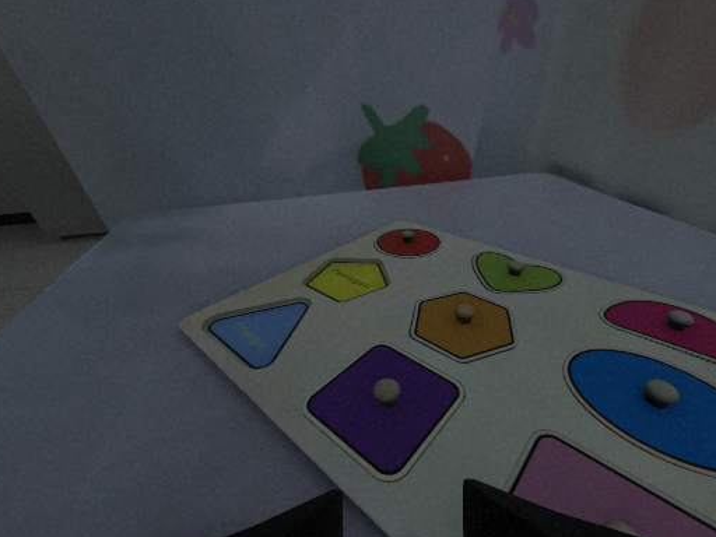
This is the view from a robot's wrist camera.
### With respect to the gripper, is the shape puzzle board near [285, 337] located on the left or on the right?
Left

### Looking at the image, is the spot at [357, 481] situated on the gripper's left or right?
Left

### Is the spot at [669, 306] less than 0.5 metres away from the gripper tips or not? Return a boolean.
True

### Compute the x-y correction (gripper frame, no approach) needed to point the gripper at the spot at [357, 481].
Left: 0.018 metres, then down: 0.019 metres

